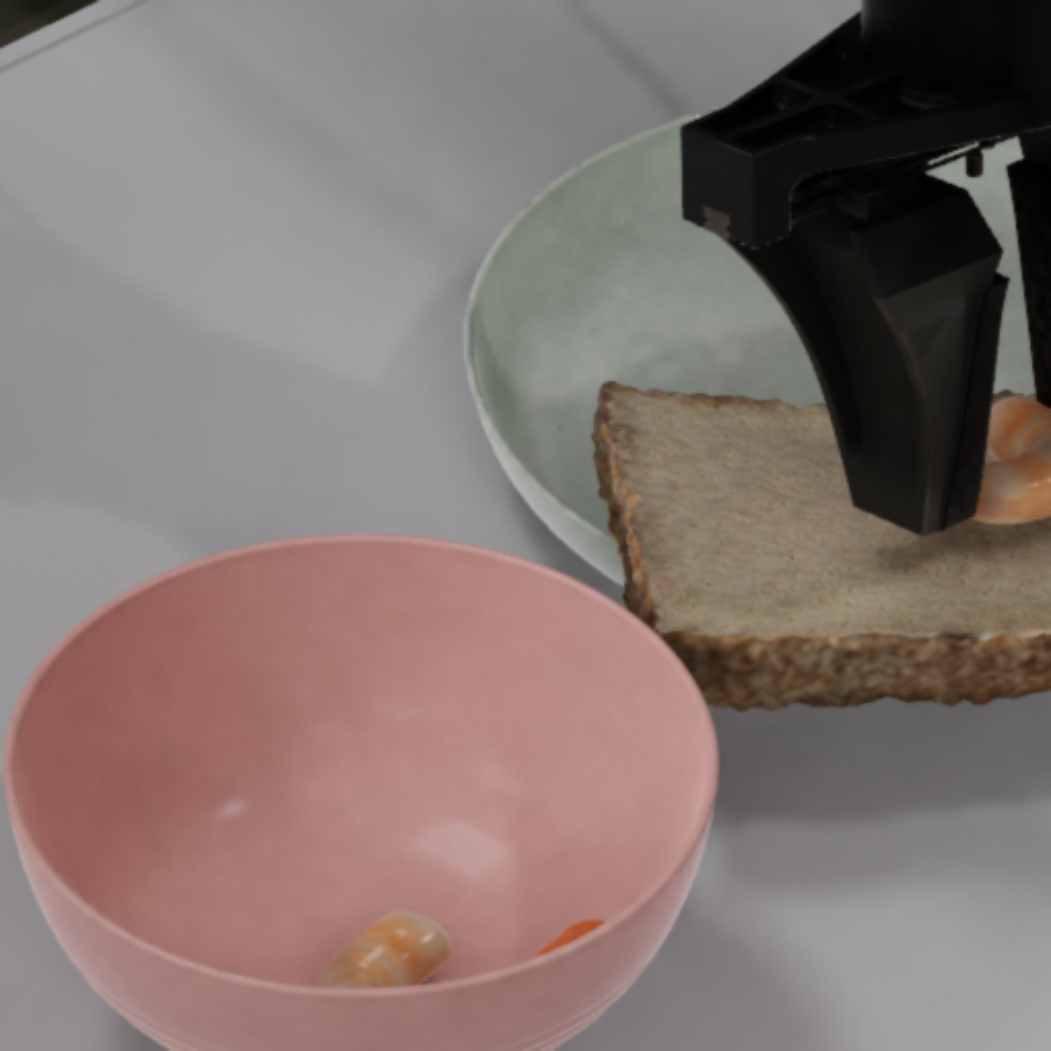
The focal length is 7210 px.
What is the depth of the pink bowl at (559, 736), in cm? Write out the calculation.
Actual size ≈ 12.8 cm
Edge pixels: (10, 819), (710, 819)
Size in the image = 710 − 10 = 700 px
Distance from the camera = focal length × actual size / size in the image = 7210 × 12.8 / 700 = 131.8 cm
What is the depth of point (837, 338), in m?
1.385
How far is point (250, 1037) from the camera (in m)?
1.282
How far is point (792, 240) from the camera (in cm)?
137.3
